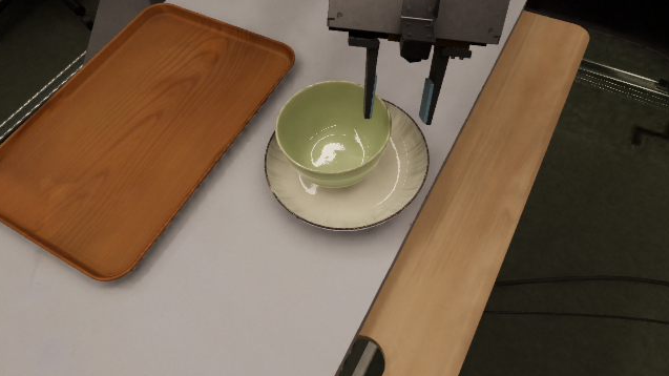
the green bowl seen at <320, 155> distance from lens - 527 mm
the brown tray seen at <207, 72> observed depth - 629 mm
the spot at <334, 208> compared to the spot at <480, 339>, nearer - the spot at <334, 208>
